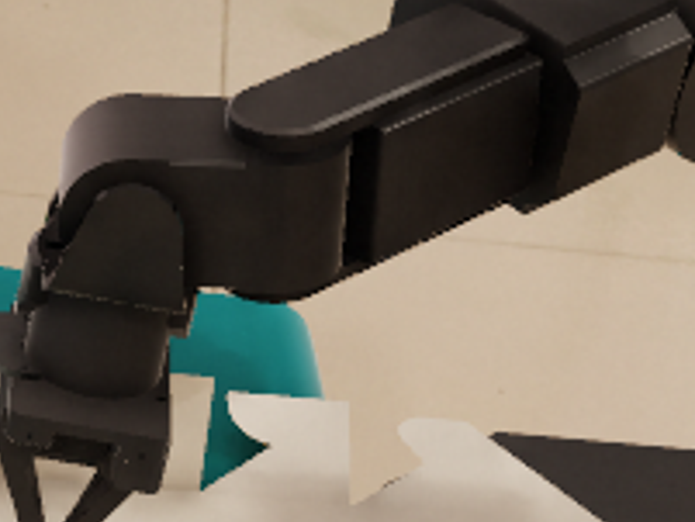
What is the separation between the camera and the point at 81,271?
4.844ft

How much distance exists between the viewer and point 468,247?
8.687 ft

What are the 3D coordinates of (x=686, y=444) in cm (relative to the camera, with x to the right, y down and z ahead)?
(21.8, 11.8, 244.9)

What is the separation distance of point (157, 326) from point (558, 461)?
475mm

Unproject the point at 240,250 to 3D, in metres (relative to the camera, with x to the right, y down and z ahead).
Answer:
(-0.042, -0.004, 1.485)

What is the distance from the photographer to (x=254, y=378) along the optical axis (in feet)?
5.781

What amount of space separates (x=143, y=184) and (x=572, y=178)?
21.2cm

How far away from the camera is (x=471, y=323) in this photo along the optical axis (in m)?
2.553

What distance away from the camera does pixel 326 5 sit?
2970mm

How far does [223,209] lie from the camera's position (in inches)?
58.09

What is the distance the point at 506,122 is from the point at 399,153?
0.068 metres

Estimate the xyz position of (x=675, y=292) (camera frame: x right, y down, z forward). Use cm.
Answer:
(22.7, 2.2, 262.8)

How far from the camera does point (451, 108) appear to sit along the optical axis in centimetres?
152.4

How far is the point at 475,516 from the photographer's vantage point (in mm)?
1677

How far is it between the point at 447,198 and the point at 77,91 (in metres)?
1.265

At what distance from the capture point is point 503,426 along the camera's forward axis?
96.03 inches
